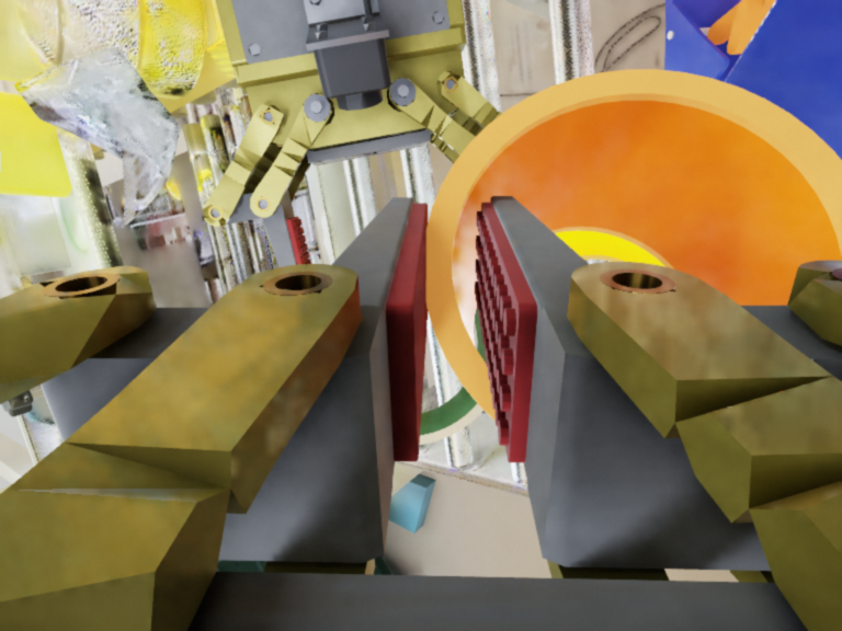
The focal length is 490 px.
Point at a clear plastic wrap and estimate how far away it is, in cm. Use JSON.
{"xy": [74, 92], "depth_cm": 35.3}
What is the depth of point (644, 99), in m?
0.10
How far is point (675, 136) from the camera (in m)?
0.10
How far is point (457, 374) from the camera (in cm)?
8.7
